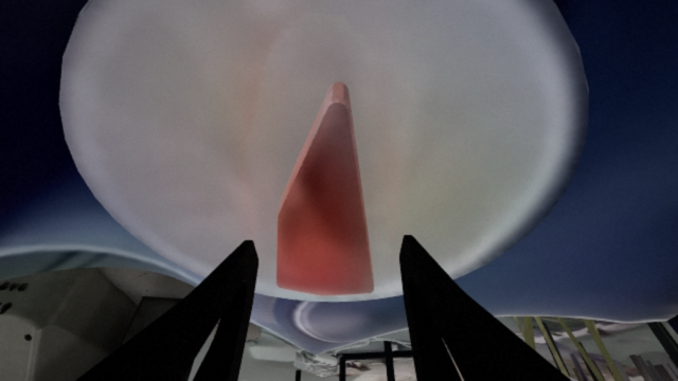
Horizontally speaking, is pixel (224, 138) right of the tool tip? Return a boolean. False
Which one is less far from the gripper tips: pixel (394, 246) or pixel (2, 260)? pixel (394, 246)
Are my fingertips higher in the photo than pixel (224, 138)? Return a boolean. False
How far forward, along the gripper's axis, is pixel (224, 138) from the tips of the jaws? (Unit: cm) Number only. 1.3
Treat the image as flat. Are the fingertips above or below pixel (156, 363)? Above
